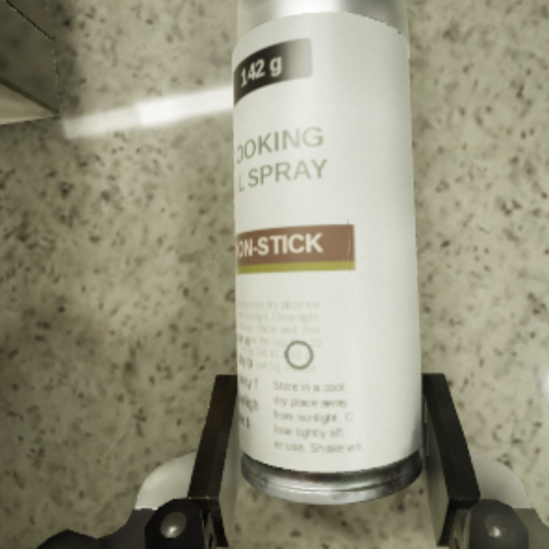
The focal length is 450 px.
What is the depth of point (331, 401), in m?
0.105
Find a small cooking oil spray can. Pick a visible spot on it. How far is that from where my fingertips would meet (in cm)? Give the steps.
Where the fingertips would meet: at (329, 386), depth ≈ 13.6 cm
Small cooking oil spray can: at (323, 434), depth ≈ 10.5 cm
Forward = object depth - fingertip depth = 10.5 - 13.6 = -3.1 cm
Right of the fingertips ≈ -0.2 cm
Down from the fingertips ≈ 0.2 cm
Total distance = sqrt(forward^2 + right^2 + down^2) = sqrt((-3.1)^2 + (-0.2)^2 + 0.2^2) = 3.1 cm
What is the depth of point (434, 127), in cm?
17.8
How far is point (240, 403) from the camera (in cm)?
12.1
